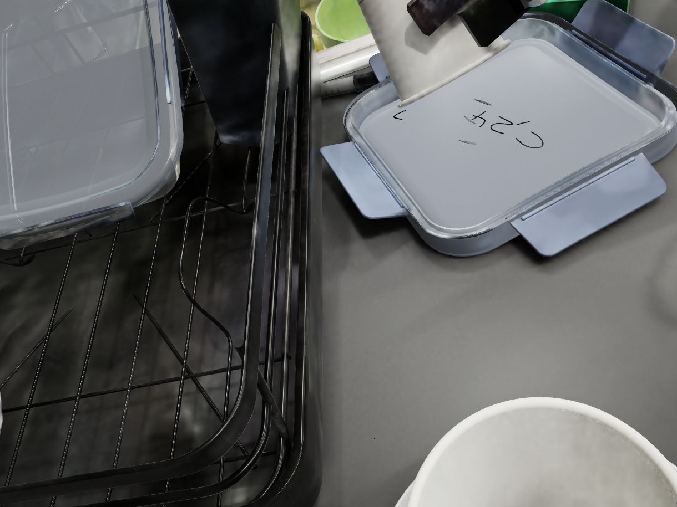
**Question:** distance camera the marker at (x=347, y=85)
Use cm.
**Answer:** roughly 48.4 centimeters

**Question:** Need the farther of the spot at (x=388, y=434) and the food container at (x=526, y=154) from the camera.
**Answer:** the food container at (x=526, y=154)

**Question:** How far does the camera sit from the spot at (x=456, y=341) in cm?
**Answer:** roughly 33.4 centimeters

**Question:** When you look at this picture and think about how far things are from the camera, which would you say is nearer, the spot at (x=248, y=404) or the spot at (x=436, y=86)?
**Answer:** the spot at (x=248, y=404)

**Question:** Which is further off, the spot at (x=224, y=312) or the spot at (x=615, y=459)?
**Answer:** the spot at (x=224, y=312)

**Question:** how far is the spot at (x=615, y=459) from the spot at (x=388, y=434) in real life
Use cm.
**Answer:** roughly 13.4 centimeters

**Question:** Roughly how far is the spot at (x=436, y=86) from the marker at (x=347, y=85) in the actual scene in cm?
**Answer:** roughly 11.0 centimeters

